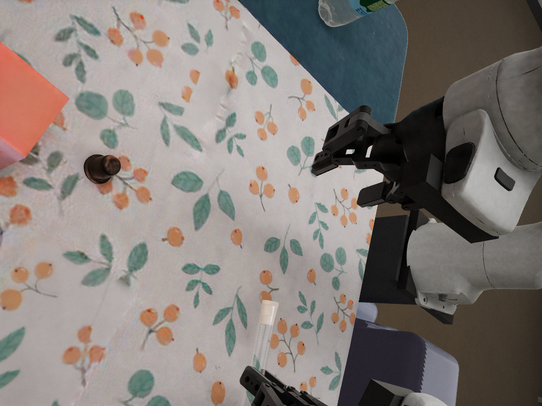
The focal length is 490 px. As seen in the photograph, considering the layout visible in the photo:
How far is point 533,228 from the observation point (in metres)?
0.821

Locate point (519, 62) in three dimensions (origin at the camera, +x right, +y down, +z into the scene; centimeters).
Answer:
(17.4, -9.8, 34.4)

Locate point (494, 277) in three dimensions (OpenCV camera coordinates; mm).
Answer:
(388, 129, 855)

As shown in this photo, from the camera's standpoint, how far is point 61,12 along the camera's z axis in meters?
0.518

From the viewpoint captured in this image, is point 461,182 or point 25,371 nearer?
point 461,182

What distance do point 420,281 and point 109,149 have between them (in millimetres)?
646

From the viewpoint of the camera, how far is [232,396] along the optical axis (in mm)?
625

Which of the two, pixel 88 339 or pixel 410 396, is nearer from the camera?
pixel 410 396

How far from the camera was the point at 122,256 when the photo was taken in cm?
53.6

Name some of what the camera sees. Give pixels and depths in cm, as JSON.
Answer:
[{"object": "small dark flanged cylinder", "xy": [96, 164], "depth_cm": 50.6}, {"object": "glass tube", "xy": [267, 322], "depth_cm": 56.5}]

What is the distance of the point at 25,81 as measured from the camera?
0.418 metres

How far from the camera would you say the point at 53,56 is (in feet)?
1.663

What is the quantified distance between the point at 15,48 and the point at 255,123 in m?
0.322

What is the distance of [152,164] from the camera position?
1.894ft

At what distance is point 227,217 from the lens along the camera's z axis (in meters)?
0.649

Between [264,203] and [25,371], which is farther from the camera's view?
[264,203]

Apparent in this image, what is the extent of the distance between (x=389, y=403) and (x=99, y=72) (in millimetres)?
444

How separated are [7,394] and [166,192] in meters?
0.261
